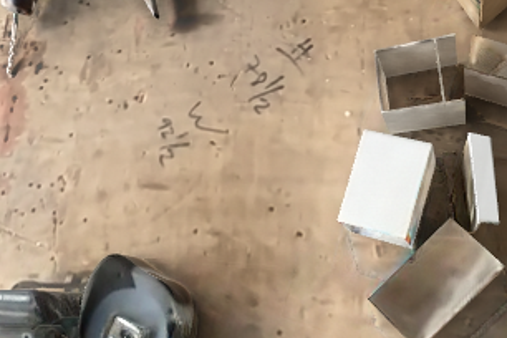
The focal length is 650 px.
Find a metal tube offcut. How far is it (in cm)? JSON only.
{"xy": [433, 299], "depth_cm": 40.8}
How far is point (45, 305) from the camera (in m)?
0.474
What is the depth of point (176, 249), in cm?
50.5
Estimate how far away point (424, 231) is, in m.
0.447
